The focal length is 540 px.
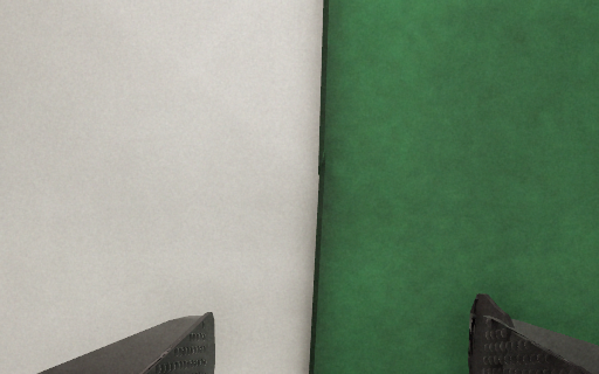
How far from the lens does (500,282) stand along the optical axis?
113 millimetres

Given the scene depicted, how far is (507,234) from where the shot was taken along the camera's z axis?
0.110m

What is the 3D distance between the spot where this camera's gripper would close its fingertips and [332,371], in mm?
37

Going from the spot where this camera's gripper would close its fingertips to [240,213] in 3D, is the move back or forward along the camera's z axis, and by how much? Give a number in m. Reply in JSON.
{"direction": "forward", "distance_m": 0.031}

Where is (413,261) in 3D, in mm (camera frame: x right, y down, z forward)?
(24, 16, 113)

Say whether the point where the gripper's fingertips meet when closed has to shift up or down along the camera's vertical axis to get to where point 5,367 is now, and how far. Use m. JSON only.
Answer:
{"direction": "down", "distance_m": 0.020}

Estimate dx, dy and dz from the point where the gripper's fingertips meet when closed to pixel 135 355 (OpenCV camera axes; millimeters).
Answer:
(-25, -6, -27)

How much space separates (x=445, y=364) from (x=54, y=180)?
0.096m

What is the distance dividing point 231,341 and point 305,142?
0.051m

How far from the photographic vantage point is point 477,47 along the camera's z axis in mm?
102

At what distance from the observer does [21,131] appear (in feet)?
0.393

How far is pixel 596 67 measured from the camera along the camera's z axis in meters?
0.101

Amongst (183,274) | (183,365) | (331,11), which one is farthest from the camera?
(183,274)

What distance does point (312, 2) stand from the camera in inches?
4.25

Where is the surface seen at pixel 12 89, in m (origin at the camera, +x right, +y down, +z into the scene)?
(-0.063, -0.021, 0.118)

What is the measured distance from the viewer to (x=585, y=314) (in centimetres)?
11.3

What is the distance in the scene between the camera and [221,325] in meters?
0.127

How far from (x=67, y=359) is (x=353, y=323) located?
72 millimetres

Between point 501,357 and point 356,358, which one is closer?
point 501,357

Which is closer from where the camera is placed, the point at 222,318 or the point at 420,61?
the point at 420,61

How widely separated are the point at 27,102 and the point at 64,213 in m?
0.026

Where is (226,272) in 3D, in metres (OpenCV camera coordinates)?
(-0.017, 0.020, 0.123)

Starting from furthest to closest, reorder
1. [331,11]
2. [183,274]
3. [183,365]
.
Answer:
[183,274] > [331,11] > [183,365]

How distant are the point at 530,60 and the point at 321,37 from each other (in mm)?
41

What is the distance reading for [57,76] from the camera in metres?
0.116

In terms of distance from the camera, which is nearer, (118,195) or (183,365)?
(183,365)
